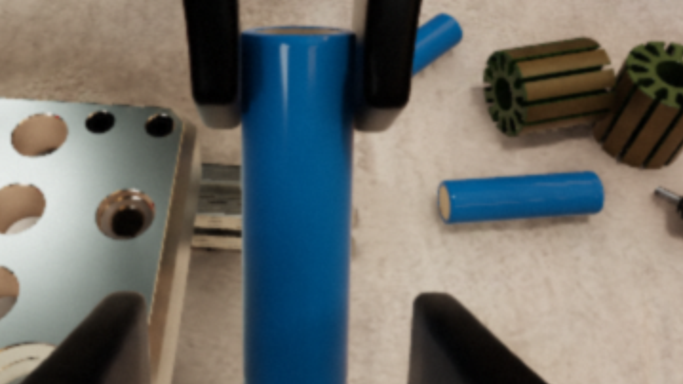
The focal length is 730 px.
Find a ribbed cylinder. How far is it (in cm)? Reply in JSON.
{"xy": [531, 105], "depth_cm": 31.2}
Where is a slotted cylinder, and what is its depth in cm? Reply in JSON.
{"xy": [657, 128], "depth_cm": 30.7}
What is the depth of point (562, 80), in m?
0.31
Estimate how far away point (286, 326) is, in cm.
11.6
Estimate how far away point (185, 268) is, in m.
0.25
